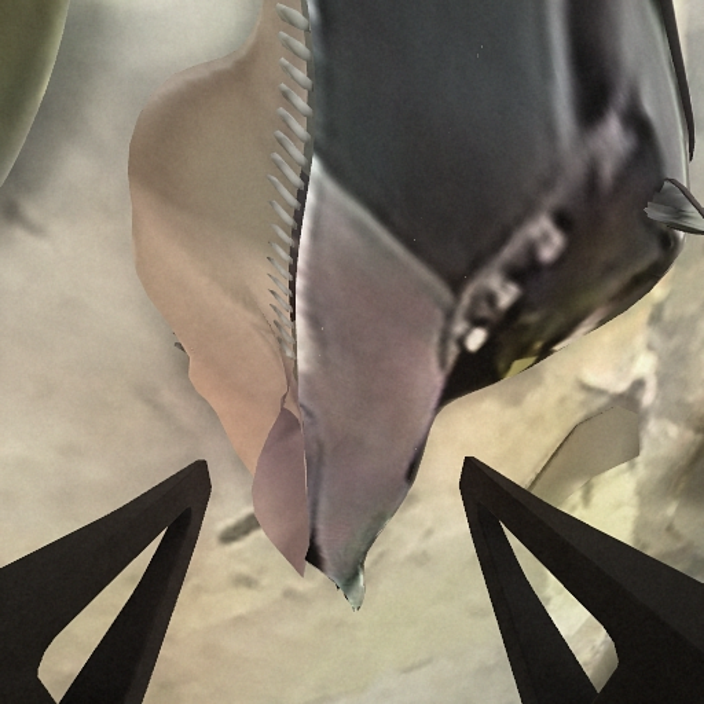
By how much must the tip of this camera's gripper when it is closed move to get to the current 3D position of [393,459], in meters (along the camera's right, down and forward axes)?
(0.023, 0.002, 0.019)

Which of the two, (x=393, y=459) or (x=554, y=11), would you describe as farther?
(x=393, y=459)

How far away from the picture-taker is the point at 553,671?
0.075 metres

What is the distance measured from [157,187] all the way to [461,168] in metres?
0.079

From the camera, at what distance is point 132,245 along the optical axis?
76 mm

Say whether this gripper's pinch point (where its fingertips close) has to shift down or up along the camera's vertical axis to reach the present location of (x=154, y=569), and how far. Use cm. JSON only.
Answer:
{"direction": "down", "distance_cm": 1.8}

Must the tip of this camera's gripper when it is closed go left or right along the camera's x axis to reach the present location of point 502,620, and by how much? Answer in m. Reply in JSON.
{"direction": "right", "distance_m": 0.046}

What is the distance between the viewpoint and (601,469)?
0.171m

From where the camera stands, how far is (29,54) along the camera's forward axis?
0.071 metres

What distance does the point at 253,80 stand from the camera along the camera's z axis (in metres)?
0.083

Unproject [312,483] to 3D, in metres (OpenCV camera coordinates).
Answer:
(-0.014, 0.045, 0.111)

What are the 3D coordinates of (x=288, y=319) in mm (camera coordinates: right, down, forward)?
(-17, -9, 85)

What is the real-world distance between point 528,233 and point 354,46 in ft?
0.243

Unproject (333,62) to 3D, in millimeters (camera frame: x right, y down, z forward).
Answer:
(-4, -67, 74)

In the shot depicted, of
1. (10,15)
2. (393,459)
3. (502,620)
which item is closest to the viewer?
(10,15)

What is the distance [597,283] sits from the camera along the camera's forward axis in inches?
4.99

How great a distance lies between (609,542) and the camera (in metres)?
0.063

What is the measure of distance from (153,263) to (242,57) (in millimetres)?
60

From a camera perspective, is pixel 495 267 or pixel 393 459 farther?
pixel 393 459

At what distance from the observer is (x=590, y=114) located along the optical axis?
0.280ft

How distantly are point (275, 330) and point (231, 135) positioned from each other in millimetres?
51

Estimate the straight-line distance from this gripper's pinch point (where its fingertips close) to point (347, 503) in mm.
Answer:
21

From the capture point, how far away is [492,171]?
0.306 ft

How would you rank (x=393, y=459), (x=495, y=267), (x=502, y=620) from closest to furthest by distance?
(x=502, y=620)
(x=495, y=267)
(x=393, y=459)

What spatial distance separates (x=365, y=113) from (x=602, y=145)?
6.9 centimetres

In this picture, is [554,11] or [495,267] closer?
[554,11]

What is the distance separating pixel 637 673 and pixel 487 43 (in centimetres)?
12.4
